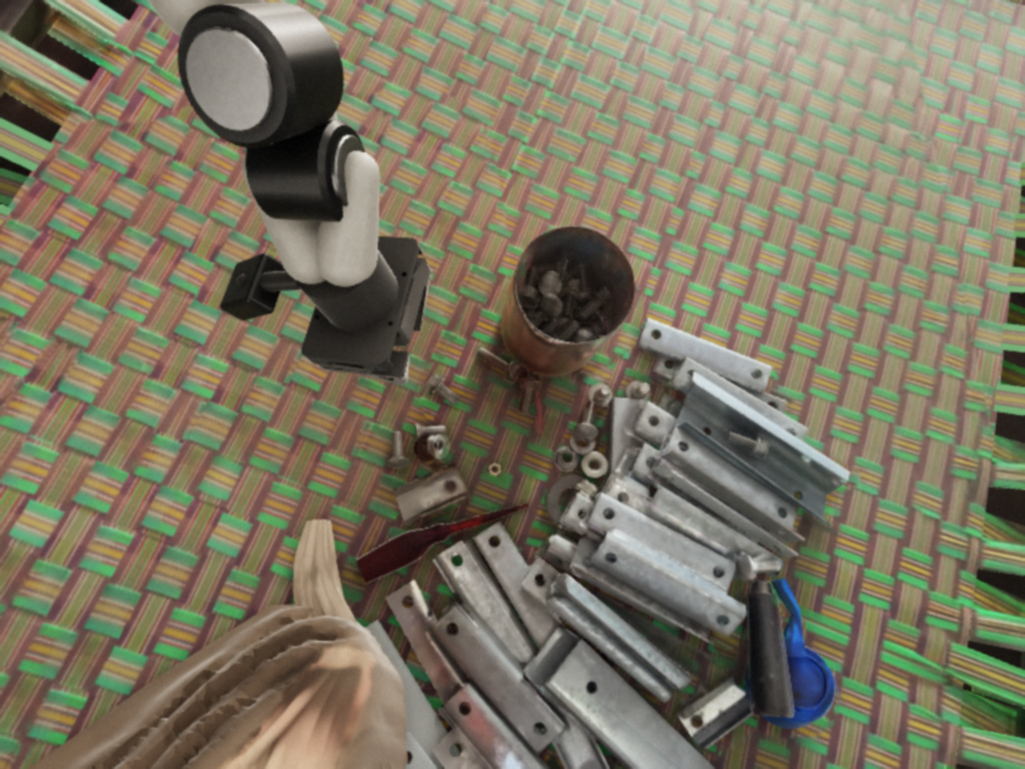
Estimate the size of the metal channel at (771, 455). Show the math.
True size ≈ 17.4 cm
Edges: (684, 399), (829, 493)
Size in pixels = √((829 − 684)² + (493 − 399)²) = 173 px
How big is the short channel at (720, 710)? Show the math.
True size ≈ 6.6 cm
Edges: (688, 732), (747, 693)
Size in pixels = √((747 − 688)² + (732 − 693)²) = 71 px
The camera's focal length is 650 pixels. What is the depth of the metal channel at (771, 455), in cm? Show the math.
Depth = focal length × true size / size in pixels = 650 × 17.4 / 173 = 65.4 cm
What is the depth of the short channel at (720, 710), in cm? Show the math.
Depth = focal length × true size / size in pixels = 650 × 6.6 / 71 = 60.4 cm
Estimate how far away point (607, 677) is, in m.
0.58
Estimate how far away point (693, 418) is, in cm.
66.0
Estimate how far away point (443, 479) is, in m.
0.64
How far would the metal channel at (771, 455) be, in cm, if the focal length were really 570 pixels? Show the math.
Depth = focal length × true size / size in pixels = 570 × 17.4 / 173 = 57.3 cm
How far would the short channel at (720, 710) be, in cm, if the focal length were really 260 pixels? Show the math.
Depth = focal length × true size / size in pixels = 260 × 6.6 / 71 = 24.2 cm
